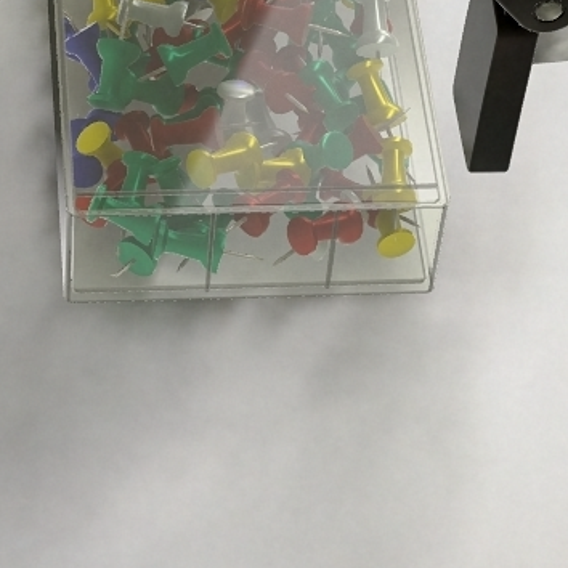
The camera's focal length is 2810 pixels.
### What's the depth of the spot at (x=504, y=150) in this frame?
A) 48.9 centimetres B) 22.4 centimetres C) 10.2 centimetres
A

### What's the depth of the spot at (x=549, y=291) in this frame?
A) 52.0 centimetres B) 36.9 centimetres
A

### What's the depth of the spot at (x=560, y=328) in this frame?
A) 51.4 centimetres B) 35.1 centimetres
A

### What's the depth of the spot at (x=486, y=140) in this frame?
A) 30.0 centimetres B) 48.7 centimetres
B

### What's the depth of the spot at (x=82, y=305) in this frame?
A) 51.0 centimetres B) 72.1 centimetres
A

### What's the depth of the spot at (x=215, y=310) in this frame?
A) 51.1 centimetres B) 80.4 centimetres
A

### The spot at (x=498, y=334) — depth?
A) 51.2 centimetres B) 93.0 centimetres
A

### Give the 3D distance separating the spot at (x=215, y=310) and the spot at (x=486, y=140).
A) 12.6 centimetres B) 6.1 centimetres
B

